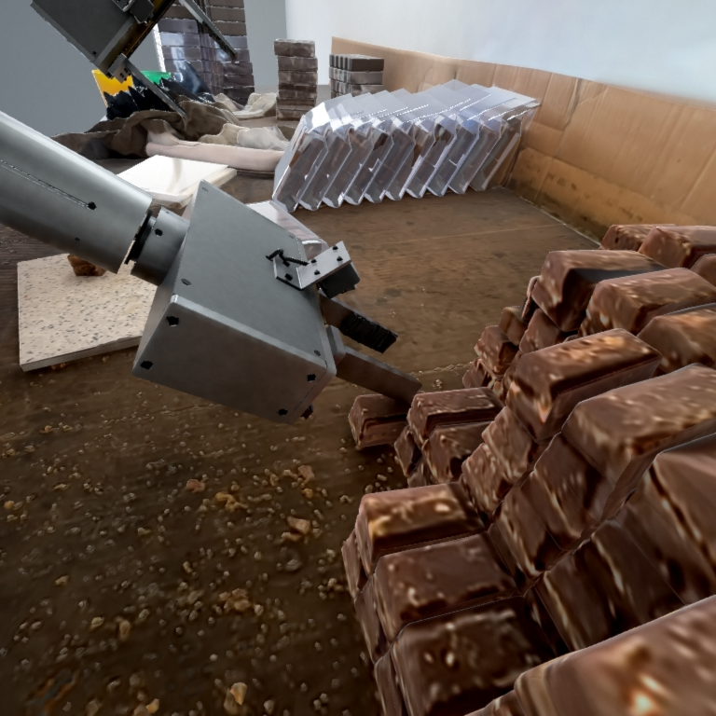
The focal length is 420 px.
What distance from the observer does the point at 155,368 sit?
0.602 ft

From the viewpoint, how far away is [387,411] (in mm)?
299

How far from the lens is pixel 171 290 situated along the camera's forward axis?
0.180 m

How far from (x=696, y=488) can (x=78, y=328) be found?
446 mm

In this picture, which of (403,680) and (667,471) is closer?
(667,471)

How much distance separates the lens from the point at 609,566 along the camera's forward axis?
13.8 cm

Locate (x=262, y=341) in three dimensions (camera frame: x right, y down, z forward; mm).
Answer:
(-43, -7, 187)

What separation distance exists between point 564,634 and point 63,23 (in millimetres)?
717

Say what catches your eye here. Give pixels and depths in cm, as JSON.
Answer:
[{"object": "dark rectangular block", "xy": [213, 12], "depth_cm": 117.6}]

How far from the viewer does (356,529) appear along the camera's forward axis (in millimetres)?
215

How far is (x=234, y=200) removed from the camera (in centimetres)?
29.7

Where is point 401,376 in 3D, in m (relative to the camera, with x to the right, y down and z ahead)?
(0.030, 0.013, 0.288)

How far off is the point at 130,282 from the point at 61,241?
0.277 m

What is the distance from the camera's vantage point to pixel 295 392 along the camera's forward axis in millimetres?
210

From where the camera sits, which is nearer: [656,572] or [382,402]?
[656,572]

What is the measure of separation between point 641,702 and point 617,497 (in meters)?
0.069

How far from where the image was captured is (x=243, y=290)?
8.24 inches

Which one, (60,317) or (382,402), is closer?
(382,402)
